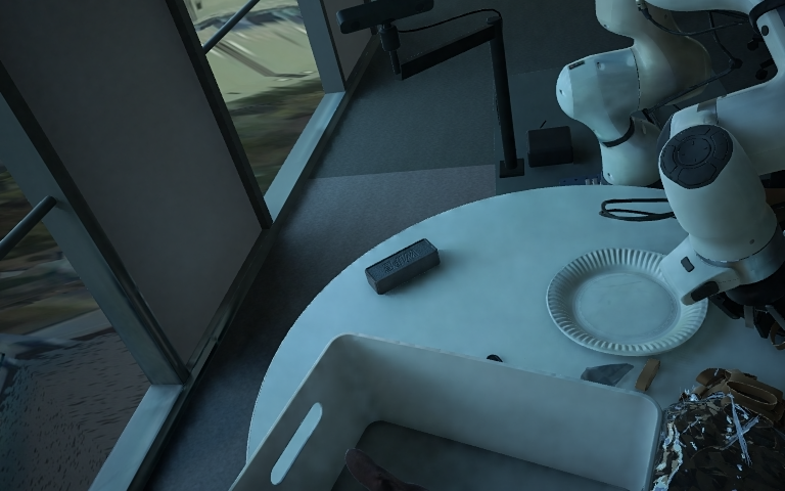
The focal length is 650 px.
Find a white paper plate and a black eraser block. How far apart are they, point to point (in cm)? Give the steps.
White paper plate: pixel (619, 312), depth ≈ 95.2 cm
Black eraser block: pixel (375, 273), depth ≈ 110.1 cm
Gap in the image plane ≈ 36.5 cm
Depth gap = 110.1 − 95.2 = 14.9 cm
Distance = √(gap in the image plane² + depth gap²) = √(36.5² + 14.9²) = 39.4 cm
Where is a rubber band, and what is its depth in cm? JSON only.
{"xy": [749, 389], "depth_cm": 73.0}
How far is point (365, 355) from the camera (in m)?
0.820
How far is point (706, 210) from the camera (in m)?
0.646
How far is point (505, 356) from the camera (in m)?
0.939
